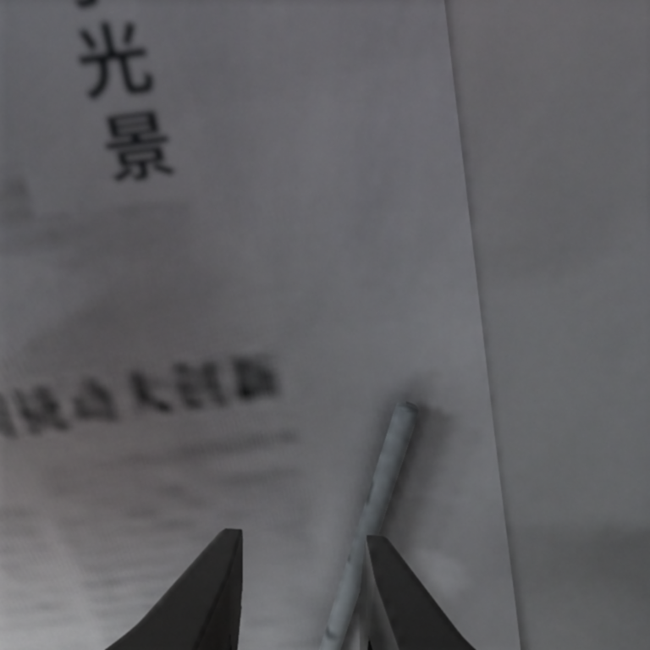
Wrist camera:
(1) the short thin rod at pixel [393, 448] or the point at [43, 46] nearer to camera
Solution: The point at [43, 46]
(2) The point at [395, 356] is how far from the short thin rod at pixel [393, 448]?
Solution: 1.7 centimeters
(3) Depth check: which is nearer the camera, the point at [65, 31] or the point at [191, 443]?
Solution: The point at [65, 31]
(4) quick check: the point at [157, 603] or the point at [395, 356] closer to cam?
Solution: The point at [157, 603]
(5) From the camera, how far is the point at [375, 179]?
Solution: 12.6 centimeters
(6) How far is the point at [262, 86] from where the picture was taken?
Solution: 12.0 centimeters
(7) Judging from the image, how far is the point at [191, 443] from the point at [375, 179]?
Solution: 6.2 centimeters
